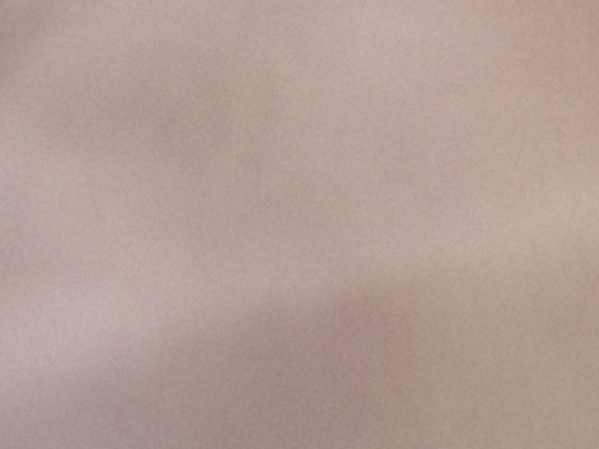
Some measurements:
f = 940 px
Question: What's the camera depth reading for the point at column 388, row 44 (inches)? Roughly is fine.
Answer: approximately 3 in

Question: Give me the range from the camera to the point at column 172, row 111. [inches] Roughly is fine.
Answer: approximately 3 in

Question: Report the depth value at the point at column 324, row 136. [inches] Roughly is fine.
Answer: approximately 3 in

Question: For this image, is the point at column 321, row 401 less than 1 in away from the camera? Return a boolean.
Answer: false

